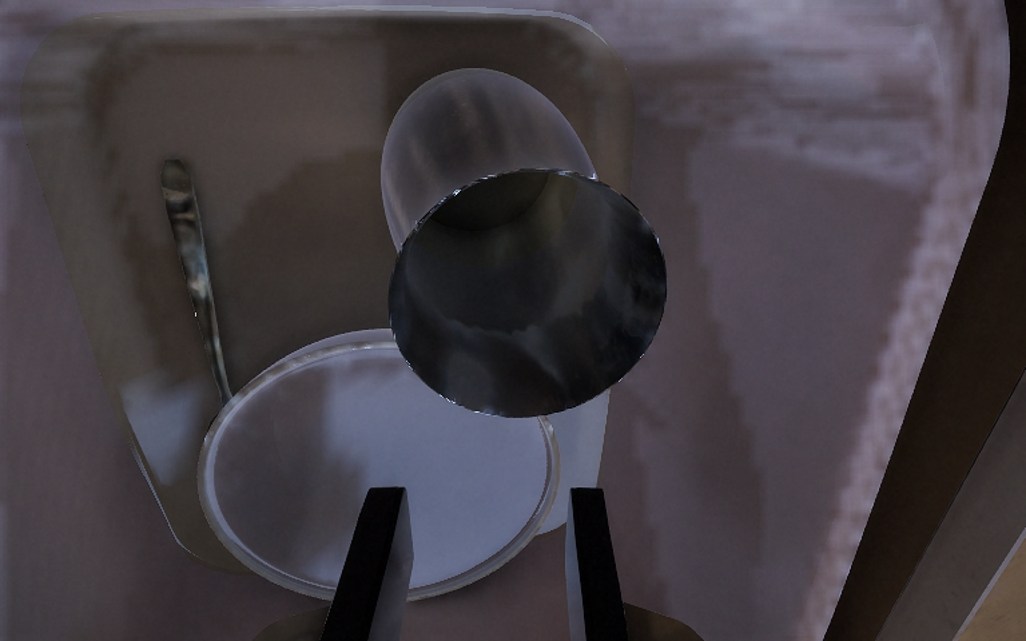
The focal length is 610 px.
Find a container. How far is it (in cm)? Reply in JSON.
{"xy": [589, 315], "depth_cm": 20.9}
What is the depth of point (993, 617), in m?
0.18
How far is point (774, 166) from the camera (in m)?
0.19
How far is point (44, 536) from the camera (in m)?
0.25
